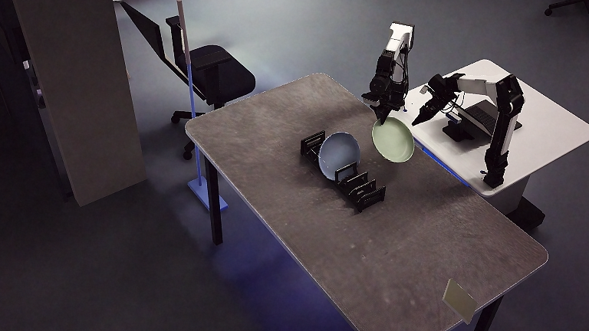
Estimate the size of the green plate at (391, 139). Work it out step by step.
True size ≈ 19.6 cm
Opposite edges: (375, 121), (410, 157)
Apparent size = sqrt((410 - 375)^2 + (157 - 121)^2) = 50 px
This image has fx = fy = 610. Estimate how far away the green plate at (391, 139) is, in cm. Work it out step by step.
Depth = focal length * true size / apparent size = 610 * 19.6 / 50 = 239.1 cm
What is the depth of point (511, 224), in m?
2.279
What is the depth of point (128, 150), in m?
3.261
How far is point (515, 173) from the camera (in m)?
2.476
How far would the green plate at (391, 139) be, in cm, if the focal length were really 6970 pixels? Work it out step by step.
Depth = focal length * true size / apparent size = 6970 * 19.6 / 50 = 2732.2 cm
